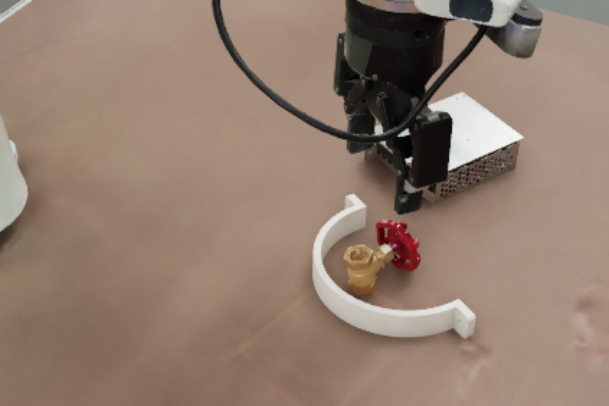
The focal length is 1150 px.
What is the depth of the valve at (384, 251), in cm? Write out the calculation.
Real size ≈ 6.6 cm
Edges: (347, 270), (413, 237)
Apparent size = √((413 - 347)² + (270 - 237)²) = 74 px
Distance from the camera = focal length · real size / apparent size = 1150 · 6.6 / 74 = 102.6 cm
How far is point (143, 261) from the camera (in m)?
1.066
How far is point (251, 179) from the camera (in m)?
1.164
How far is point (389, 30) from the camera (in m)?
0.815
